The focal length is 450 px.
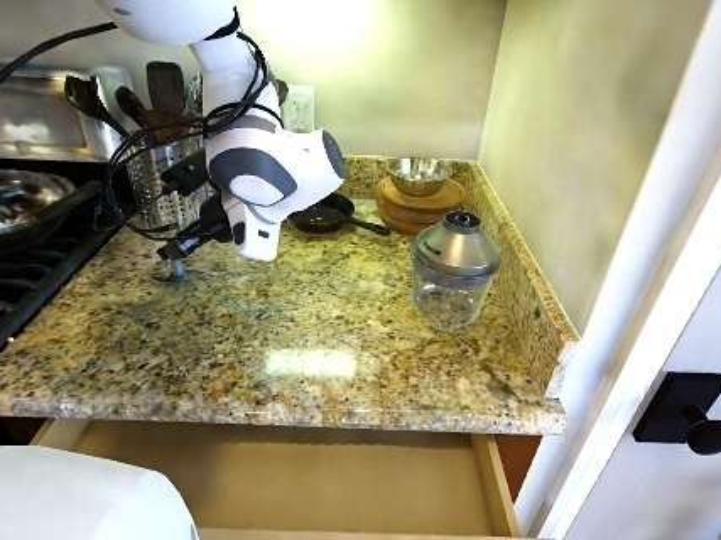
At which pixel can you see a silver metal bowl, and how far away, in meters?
(416, 174), 0.986 meters

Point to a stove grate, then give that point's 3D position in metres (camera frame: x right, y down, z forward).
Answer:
(68,265), at (-0.505, -0.007, 0.778)

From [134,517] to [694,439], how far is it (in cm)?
62.8

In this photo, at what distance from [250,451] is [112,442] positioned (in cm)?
20.6

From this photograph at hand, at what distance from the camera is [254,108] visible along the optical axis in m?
0.528

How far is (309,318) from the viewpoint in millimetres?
712

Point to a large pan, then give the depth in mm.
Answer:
[14,240], 744 mm

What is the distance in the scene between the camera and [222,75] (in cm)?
53.6

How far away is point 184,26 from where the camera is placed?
1.107ft

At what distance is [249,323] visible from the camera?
2.287 feet

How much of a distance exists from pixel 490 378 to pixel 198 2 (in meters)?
0.542

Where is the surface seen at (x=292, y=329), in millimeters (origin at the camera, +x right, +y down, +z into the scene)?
(-104, 92, 688)

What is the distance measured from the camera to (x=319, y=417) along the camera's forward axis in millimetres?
566

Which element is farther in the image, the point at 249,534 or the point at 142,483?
the point at 249,534

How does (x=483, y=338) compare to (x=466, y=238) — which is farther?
(x=483, y=338)

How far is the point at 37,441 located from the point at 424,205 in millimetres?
722

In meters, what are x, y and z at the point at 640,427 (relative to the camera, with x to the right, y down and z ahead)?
(0.381, 0.215, 0.603)

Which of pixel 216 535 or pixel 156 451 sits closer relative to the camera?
pixel 216 535

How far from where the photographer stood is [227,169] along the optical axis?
1.686ft

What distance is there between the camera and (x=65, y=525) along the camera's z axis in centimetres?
12.5

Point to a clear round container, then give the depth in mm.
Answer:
[436, 291], 657 mm
